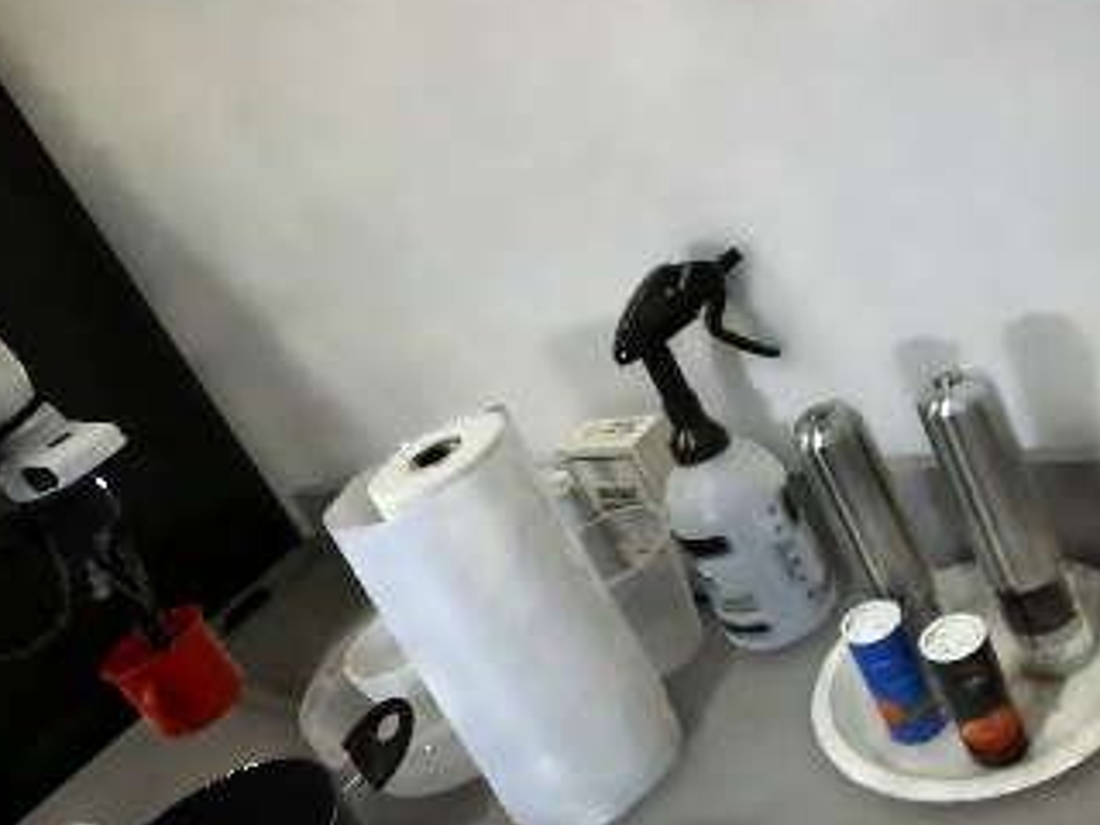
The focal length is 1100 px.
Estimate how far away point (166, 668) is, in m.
0.907
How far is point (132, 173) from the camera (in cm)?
125.6
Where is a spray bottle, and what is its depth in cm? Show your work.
Pixel: (751, 565)
Edge pixels: (707, 461), (796, 638)
Apparent size = √((796 - 707)² + (638 - 461)²) = 198 px
Real size ≈ 16.1 cm
Depth = focal length · real size / apparent size = 1100 · 16.1 / 198 = 89.4 cm
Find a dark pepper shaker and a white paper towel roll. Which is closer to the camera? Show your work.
Dark pepper shaker: pixel (974, 675), depth ≈ 64.0 cm
White paper towel roll: pixel (565, 692), depth ≈ 74.8 cm
Compare the depths: 64.0 < 74.8
Closer to the camera: dark pepper shaker
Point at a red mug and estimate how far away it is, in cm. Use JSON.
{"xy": [187, 678], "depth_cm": 91.7}
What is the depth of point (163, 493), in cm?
140.4
